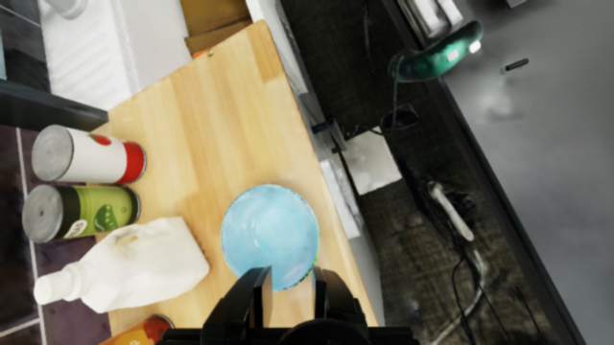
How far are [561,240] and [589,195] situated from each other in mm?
36

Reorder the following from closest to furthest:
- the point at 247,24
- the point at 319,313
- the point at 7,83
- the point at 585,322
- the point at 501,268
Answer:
the point at 319,313 → the point at 585,322 → the point at 7,83 → the point at 247,24 → the point at 501,268

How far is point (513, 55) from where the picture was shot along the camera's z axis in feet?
0.59

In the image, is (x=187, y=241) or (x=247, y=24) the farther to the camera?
(x=247, y=24)

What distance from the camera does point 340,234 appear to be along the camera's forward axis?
0.17 meters

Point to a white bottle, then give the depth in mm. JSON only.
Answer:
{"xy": [133, 278], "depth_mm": 143}

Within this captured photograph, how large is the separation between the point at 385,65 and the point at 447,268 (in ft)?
2.06

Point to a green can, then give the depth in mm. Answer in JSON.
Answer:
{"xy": [88, 205], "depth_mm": 183}

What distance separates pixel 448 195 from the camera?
0.64 meters

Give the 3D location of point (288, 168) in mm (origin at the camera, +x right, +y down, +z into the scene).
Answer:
(-15, -4, 187)

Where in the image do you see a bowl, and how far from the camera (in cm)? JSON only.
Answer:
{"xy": [281, 213], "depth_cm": 18.1}

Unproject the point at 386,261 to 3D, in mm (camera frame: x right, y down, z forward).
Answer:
(233, 261, 677)

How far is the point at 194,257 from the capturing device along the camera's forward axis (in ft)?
0.61

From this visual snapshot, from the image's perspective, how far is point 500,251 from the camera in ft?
1.99

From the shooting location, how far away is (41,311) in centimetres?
18.5

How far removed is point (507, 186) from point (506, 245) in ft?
1.96

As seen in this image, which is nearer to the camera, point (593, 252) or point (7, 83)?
point (593, 252)

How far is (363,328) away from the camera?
0.08 meters

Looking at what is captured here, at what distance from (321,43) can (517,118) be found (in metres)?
0.74

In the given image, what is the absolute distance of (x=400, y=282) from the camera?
662 millimetres
